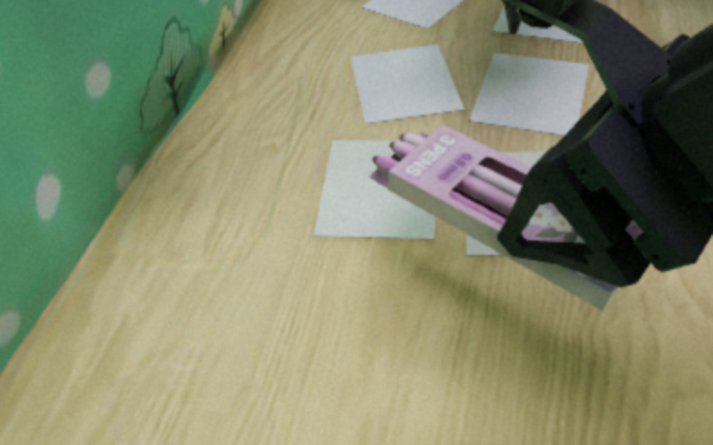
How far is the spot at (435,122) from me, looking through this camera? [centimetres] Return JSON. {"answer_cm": 52.3}
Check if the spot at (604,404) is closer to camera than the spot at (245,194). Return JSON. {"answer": true}
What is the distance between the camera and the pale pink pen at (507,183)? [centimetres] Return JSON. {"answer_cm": 35.2}
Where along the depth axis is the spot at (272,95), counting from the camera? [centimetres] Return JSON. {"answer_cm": 56.9}
